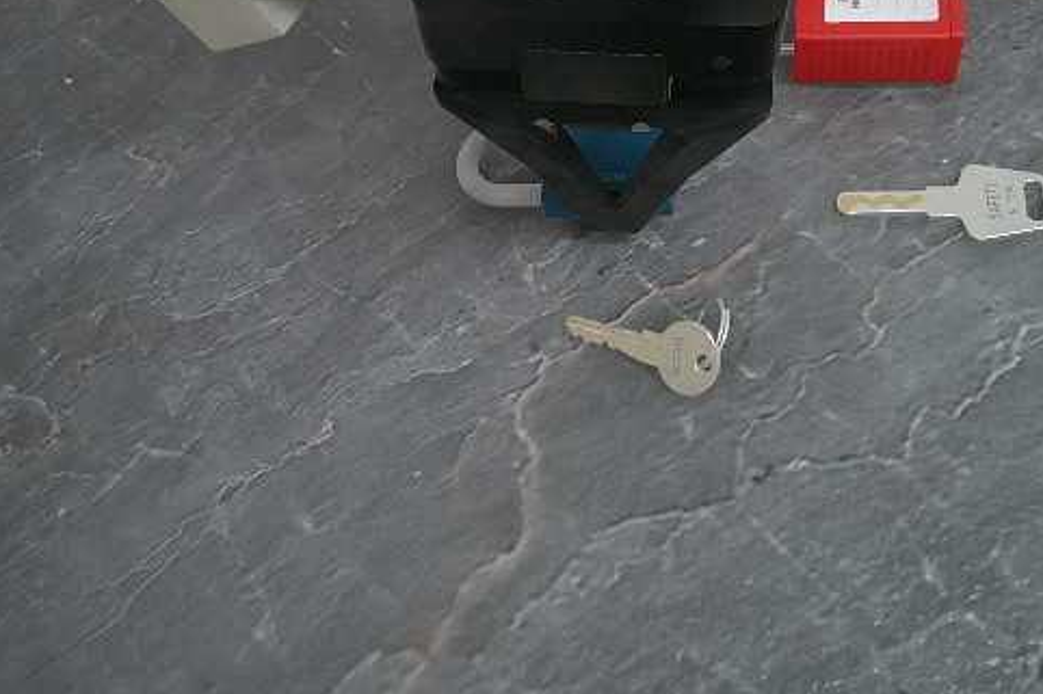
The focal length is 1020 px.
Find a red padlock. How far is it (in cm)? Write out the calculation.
Pixel: (922, 7)
Opposite edges: (796, 10), (964, 10)
Apparent size = 964 − 796 = 168 px
Physical size ≈ 4.4 cm
Depth = focal length × physical size / apparent size = 1020 × 4.4 / 168 = 26.7 cm
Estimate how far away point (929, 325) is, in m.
0.254
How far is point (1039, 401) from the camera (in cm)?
23.9
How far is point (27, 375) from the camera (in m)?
0.298
